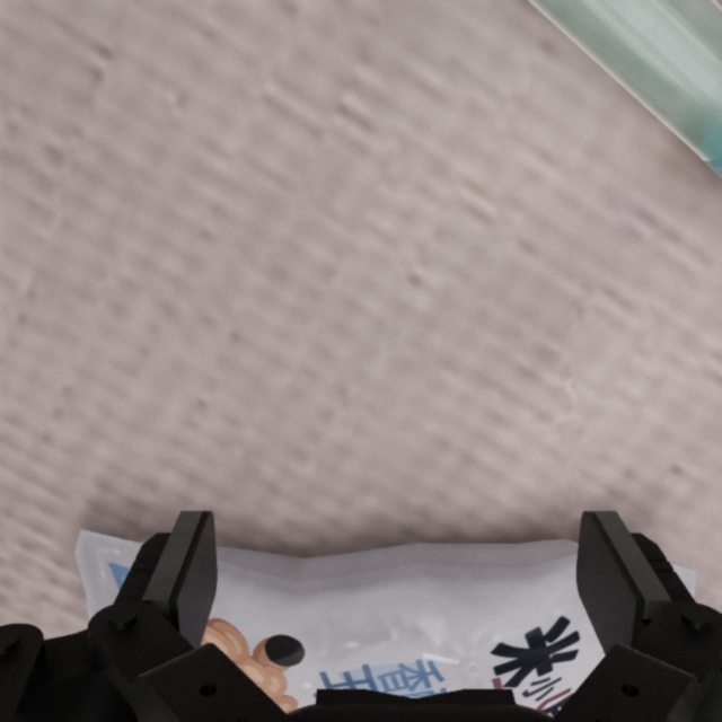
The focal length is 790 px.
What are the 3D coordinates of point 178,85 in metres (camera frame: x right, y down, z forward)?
(-0.049, -0.075, 0.214)

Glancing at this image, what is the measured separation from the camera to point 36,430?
0.246 meters

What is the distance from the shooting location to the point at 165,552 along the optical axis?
162 mm

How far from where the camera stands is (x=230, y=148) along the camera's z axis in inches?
8.63

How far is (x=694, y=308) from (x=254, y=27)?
149 mm

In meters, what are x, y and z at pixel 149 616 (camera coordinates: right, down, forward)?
(-0.037, 0.045, 0.140)

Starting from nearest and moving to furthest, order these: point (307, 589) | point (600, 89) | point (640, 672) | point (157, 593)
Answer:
point (640, 672)
point (157, 593)
point (600, 89)
point (307, 589)

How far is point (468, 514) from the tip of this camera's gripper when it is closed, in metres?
0.071

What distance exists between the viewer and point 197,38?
0.211 m

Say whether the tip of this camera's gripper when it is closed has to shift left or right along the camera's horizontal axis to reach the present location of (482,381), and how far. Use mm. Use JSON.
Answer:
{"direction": "right", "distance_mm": 29}

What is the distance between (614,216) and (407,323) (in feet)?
0.218

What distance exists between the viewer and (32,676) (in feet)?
0.416

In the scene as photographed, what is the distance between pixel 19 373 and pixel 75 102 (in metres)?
0.083

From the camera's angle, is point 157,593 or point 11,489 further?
point 11,489

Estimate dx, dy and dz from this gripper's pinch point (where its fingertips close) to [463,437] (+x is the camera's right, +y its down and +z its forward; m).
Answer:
(0.023, -0.018, 0.057)

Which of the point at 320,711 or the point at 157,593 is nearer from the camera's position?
the point at 320,711

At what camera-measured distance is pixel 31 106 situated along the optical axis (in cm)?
21.6

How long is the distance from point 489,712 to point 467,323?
133mm

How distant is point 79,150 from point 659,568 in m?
0.182

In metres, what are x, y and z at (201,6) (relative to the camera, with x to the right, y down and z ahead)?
(-0.042, -0.093, 0.208)

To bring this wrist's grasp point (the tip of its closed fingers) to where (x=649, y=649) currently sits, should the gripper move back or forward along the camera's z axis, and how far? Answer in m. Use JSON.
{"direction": "back", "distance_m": 0.059}

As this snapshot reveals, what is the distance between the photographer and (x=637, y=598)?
0.147 meters

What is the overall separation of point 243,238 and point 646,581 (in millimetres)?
140

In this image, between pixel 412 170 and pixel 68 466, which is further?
pixel 68 466

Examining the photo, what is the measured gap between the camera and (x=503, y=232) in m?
0.227

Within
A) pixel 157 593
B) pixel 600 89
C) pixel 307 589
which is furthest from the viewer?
pixel 307 589

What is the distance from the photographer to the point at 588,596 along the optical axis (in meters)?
0.177
